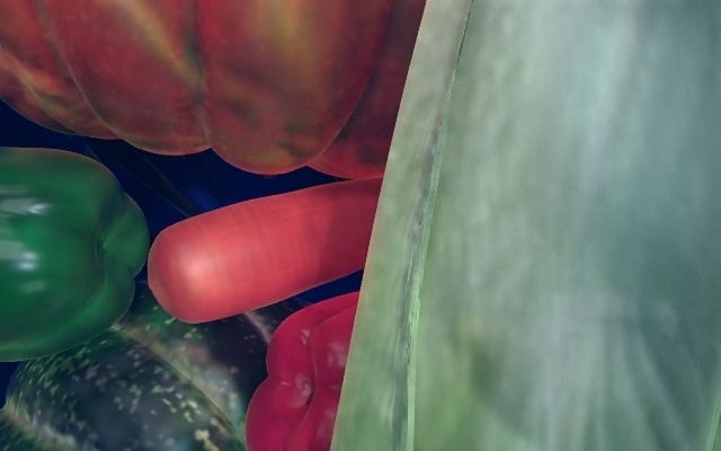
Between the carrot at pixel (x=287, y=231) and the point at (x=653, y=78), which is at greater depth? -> Looks like the carrot at pixel (x=287, y=231).
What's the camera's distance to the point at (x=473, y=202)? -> Approximately 9 cm.
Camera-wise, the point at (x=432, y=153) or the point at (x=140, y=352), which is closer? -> The point at (x=432, y=153) is nearer.
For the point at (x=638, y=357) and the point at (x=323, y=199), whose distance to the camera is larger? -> The point at (x=323, y=199) is the more distant one.
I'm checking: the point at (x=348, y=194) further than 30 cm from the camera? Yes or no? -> No.
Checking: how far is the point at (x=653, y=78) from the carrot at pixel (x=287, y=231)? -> Approximately 12 cm.
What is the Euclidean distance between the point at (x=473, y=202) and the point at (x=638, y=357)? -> Approximately 3 cm.
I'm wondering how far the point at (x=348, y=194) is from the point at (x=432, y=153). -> roughly 11 cm
